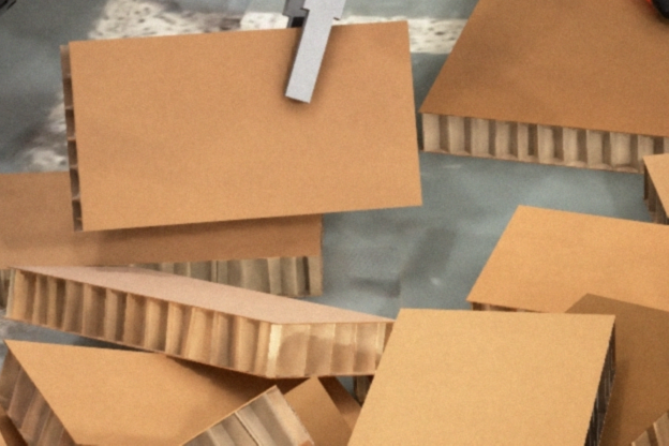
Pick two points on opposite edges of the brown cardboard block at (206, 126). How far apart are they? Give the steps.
True size: about 18.4 cm
Opposite edges: (66, 137), (414, 110)
Apparent size = sqrt((414 - 66)^2 + (137 - 110)^2) = 349 px
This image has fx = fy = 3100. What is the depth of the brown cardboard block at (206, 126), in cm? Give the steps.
Depth = focal length * true size / apparent size = 3100 * 18.4 / 349 = 163.4 cm
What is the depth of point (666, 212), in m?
1.64
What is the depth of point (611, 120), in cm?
172.2
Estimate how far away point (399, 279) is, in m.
1.65
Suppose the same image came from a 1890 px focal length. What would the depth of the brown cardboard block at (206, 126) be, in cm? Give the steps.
Depth = focal length * true size / apparent size = 1890 * 18.4 / 349 = 99.6 cm
